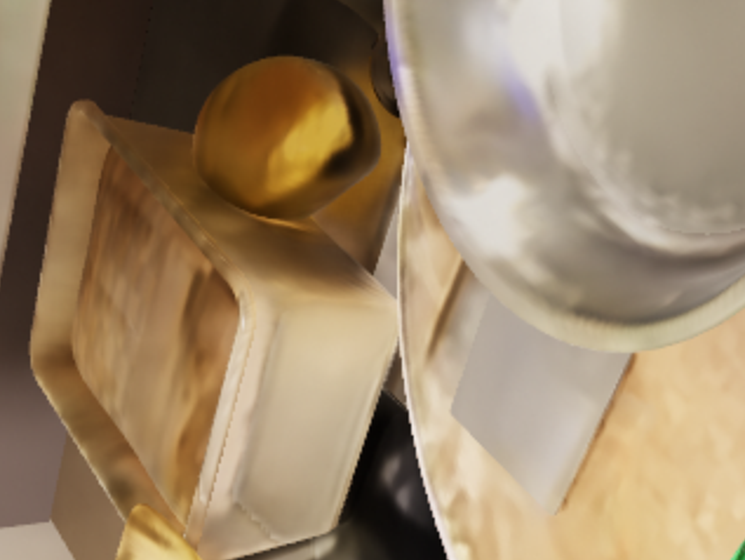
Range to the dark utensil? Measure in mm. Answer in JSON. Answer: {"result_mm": 566}
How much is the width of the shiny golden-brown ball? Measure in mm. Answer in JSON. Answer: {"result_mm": 89}
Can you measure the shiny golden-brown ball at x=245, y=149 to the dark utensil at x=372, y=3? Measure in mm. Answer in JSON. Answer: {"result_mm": 92}
